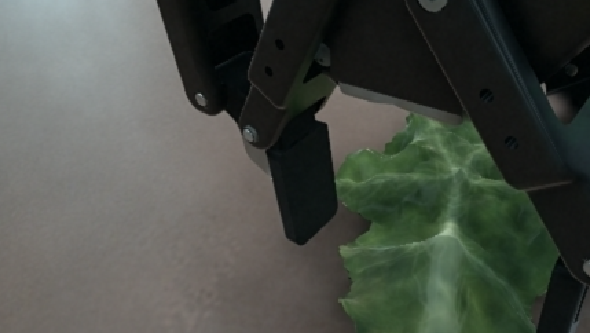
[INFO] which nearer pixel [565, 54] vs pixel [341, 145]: pixel [565, 54]
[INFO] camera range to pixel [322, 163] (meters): 0.156
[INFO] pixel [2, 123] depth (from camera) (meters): 0.308
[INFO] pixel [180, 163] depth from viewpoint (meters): 0.246
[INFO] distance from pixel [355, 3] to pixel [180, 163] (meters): 0.169
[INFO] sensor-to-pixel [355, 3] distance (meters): 0.093
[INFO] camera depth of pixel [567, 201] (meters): 0.080
